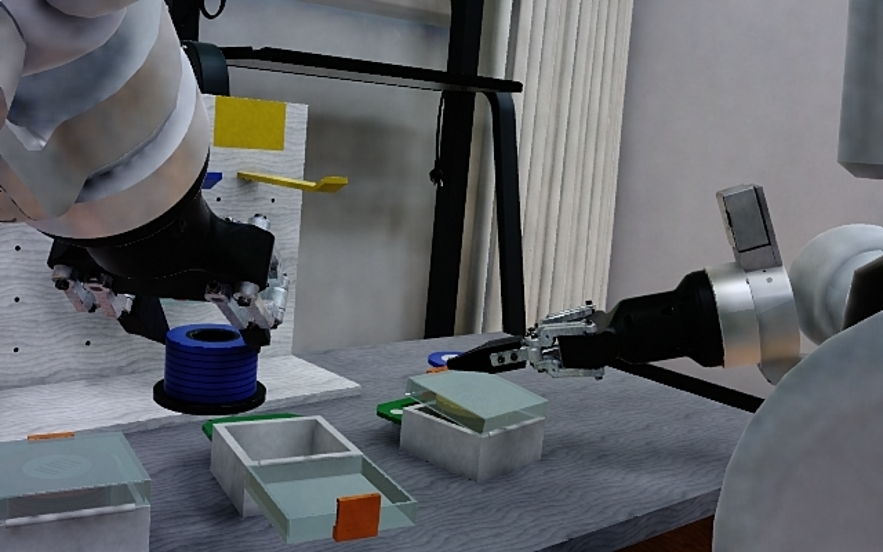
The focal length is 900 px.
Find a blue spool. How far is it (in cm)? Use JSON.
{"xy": [200, 385], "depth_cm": 46.4}
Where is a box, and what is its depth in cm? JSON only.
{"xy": [284, 483], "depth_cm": 53.7}
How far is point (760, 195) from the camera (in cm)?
61.4
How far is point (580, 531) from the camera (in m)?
0.56
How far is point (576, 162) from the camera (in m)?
1.82
